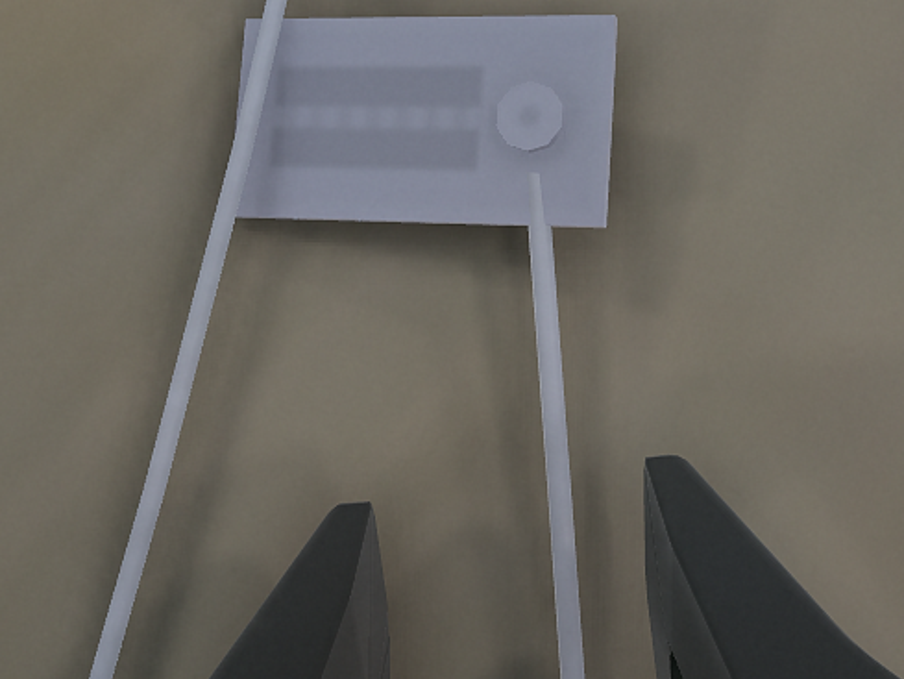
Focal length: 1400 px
**how to center the jaws on the loose pale grey tag seen at column 363, row 139? left or right, up or down, how much
Give it in cm.**
Shift 1.3 centimeters left and 1.7 centimeters up.

**how to center the jaws on the spot at column 141, row 322? left or right, up or down, how much
Give it in cm.**
Shift 3.5 centimeters left and 0.1 centimeters up.

**how to center the jaws on the spot at column 625, row 47? left or right, up or down, how much
Give it in cm.**
Shift 1.4 centimeters right and 2.0 centimeters up.

**how far forward must the claw go to be level with the loose pale grey tag seen at column 363, row 139
Give it in cm.**
3.8 centimeters more.

